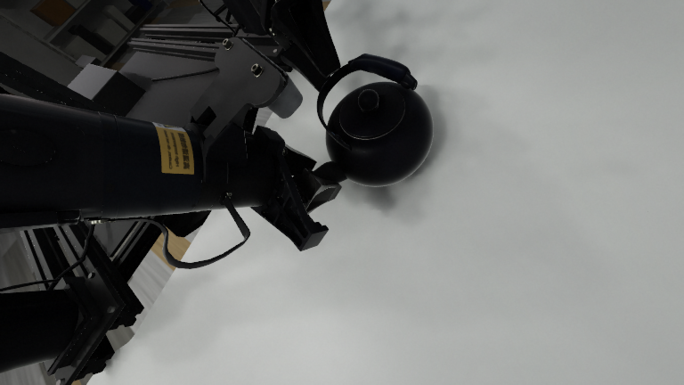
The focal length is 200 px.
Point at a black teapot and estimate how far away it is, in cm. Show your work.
Pixel: (411, 151)
Edge pixels: (365, 186), (383, 57)
Span in pixels = sqrt((383 - 365)^2 + (186 - 57)^2) = 130 px
Physical span: about 14.0 cm
Depth = focal length * physical span / span in pixels = 200 * 14.0 / 130 = 21.5 cm
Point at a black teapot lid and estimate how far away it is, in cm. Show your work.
Pixel: (379, 110)
Edge pixels: (341, 127), (402, 96)
Span in pixels = sqrt((402 - 341)^2 + (127 - 96)^2) = 68 px
Physical span: about 7.2 cm
Depth = focal length * physical span / span in pixels = 200 * 7.2 / 68 = 21.2 cm
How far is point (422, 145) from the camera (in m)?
0.214
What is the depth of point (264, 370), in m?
0.241
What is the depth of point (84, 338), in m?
0.286
